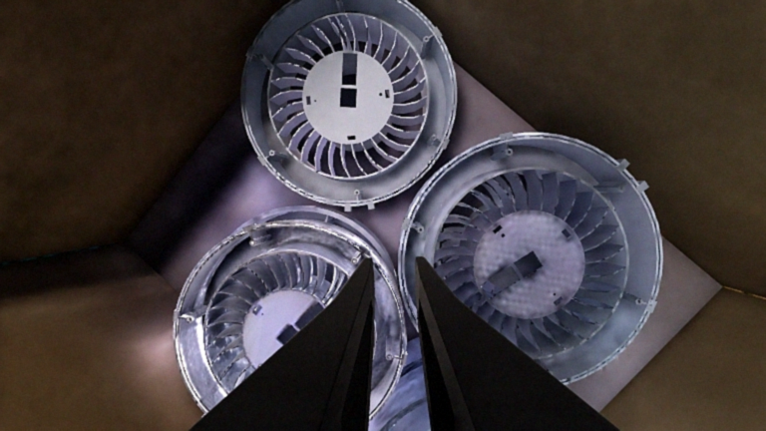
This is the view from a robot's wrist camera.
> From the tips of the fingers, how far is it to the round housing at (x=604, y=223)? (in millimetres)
163 millimetres.
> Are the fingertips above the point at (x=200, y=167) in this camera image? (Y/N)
N.
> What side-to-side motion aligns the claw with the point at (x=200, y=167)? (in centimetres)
Left: 16.8 centimetres.
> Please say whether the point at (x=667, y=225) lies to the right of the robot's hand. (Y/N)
Y.
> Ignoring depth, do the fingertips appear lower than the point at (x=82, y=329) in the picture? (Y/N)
N.
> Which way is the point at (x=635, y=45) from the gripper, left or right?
Right.
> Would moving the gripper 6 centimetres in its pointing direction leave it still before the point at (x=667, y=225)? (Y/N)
Y.
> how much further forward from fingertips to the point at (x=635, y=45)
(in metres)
0.076 metres.
